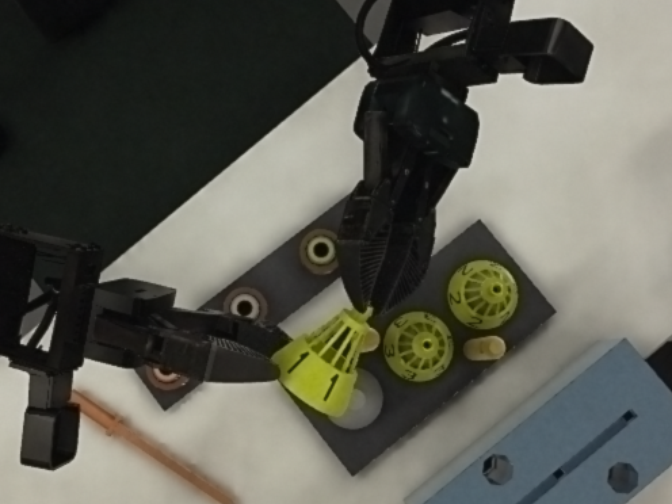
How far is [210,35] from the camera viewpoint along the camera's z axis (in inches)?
60.65

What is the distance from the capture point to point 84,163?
151.3 cm

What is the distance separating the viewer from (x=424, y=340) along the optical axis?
0.944m

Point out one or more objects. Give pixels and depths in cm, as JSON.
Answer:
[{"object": "orange-brown rod", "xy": [99, 419], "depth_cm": 100.2}, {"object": "yellow-green shuttlecock skirt", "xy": [306, 366], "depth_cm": 74.6}]

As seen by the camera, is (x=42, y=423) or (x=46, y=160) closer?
(x=42, y=423)

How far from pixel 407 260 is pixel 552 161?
1.128 feet

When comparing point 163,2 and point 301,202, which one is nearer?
point 301,202

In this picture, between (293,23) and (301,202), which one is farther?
(293,23)

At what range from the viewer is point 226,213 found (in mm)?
1042

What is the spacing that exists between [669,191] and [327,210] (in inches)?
13.34

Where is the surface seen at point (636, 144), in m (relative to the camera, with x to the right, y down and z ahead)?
(0.298, -0.108, 1.064)

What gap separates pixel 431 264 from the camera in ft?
3.377

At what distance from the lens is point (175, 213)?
3.414 feet

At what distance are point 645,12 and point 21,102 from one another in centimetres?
89.5

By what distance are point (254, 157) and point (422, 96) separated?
0.323m

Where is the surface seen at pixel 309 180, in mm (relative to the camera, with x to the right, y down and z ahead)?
(-26, -71, 1049)

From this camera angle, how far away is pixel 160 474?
3.323 ft

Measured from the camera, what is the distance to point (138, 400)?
1.020 m
